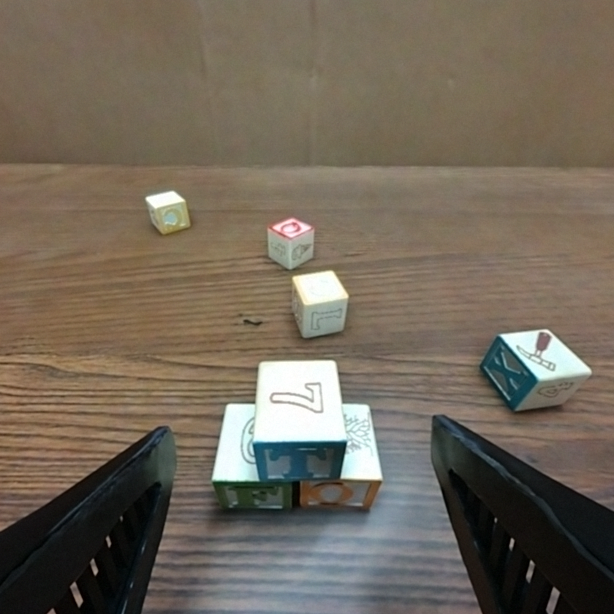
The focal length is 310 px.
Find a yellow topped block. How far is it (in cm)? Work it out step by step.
Pixel: (325, 311)
Opposite edges: (315, 273), (325, 334)
Size in the image = sqrt((325 - 315)^2 + (334 - 273)^2) = 62 px
Physical size: about 4.1 cm
Depth = focal length * physical size / size in the image = 310 * 4.1 / 62 = 20.5 cm
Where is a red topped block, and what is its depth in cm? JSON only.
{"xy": [293, 233], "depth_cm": 25.8}
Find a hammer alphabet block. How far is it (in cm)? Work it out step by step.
Pixel: (522, 359)
Opposite edges: (502, 399), (558, 339)
Size in the image = sqrt((558 - 502)^2 + (399 - 339)^2) = 82 px
Physical size: about 4.3 cm
Depth = focal length * physical size / size in the image = 310 * 4.3 / 82 = 16.3 cm
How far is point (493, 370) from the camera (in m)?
0.178
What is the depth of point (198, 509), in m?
0.130
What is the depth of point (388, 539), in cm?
12.3
